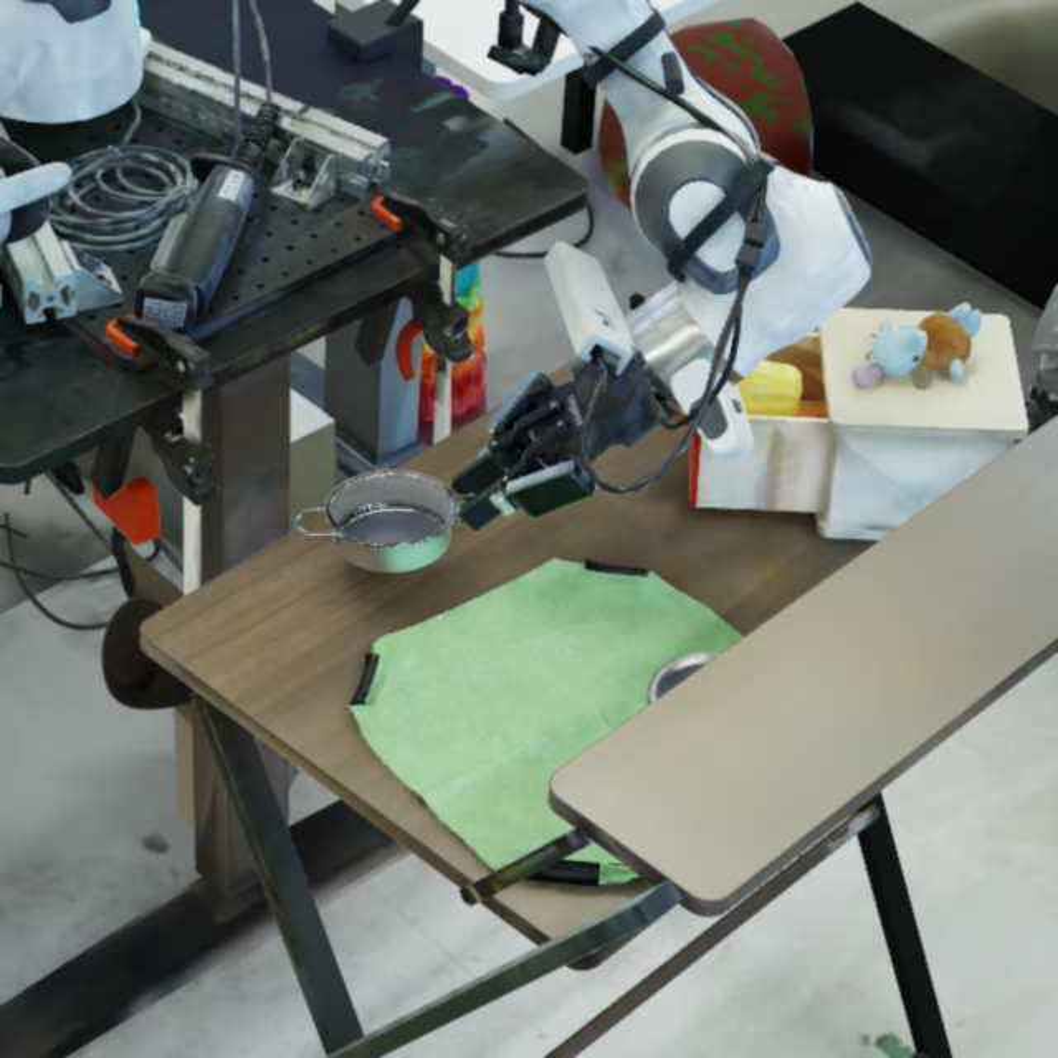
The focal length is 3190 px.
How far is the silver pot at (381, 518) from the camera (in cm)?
240.5
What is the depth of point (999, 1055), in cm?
298.1
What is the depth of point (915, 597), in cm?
221.3
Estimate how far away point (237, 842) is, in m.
2.935
